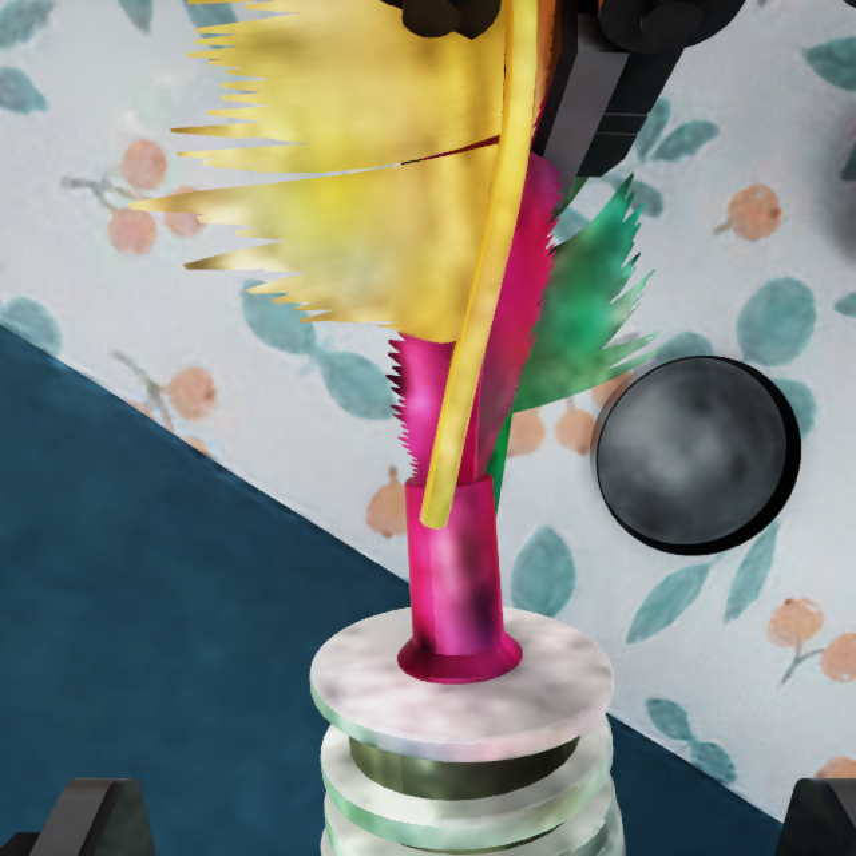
In the gripper's camera frame, the direction toward the spot at pixel (467, 87) is up.
Distance from the fingertips to the spot at pixel (173, 557): 266 mm.
With respect to the gripper tips, the lateral displacement of the spot at pixel (244, 650) is 88 mm left.
The forward distance from the fingertips along the gripper's pointing direction to the spot at pixel (244, 650) is 200 mm.
The spot at pixel (467, 87) lies at roughly 70 mm from the camera.
